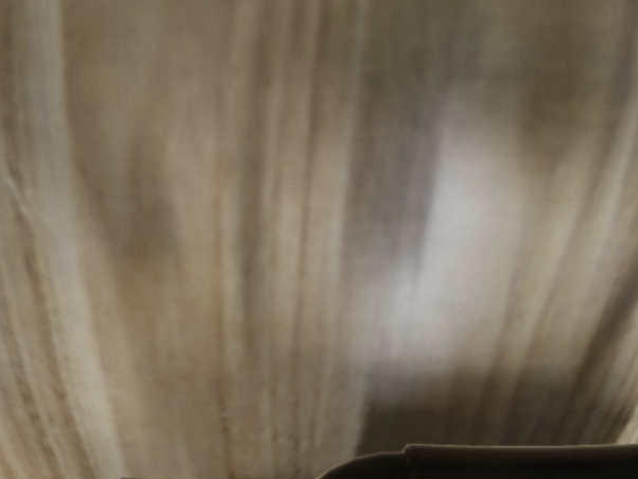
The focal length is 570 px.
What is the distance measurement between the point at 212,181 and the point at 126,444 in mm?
91

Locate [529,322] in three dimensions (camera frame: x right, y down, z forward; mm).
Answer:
(51, 20, 129)

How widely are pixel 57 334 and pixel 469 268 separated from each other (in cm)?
10.3

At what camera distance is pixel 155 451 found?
0.511ft

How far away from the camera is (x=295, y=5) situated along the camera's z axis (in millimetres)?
96

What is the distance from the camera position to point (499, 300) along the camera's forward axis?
126mm

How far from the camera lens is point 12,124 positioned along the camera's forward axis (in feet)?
0.351

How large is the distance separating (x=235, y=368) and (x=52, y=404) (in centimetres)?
6.0

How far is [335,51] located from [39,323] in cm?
9.9

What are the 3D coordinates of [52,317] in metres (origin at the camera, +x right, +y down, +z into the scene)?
(-0.068, 0.020, 0.132)

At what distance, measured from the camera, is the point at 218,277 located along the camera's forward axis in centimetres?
12.4

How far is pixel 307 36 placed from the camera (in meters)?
0.098

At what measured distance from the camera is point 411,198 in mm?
114

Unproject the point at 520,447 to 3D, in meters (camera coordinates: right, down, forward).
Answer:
(0.024, 0.025, 0.062)

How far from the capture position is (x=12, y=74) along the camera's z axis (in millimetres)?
101

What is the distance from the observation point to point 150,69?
0.333 ft
